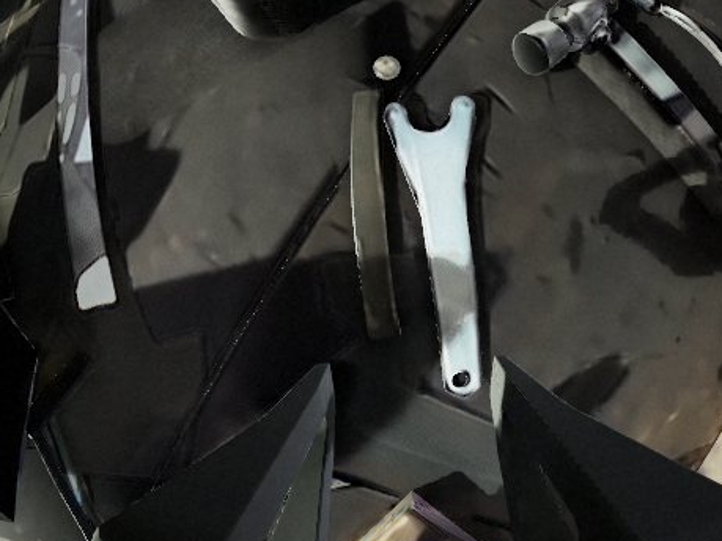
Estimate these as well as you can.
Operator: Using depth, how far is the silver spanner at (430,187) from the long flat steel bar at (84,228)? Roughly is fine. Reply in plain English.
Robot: Between the silver spanner at (430,187) and the long flat steel bar at (84,228), the distance is 18 cm.
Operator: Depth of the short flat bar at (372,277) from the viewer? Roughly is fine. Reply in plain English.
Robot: The range from the camera to the short flat bar at (372,277) is 20 cm.
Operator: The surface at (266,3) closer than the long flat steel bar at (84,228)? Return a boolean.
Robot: True
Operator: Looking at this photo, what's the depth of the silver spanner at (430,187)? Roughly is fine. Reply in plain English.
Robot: The camera is separated from the silver spanner at (430,187) by 20 cm.
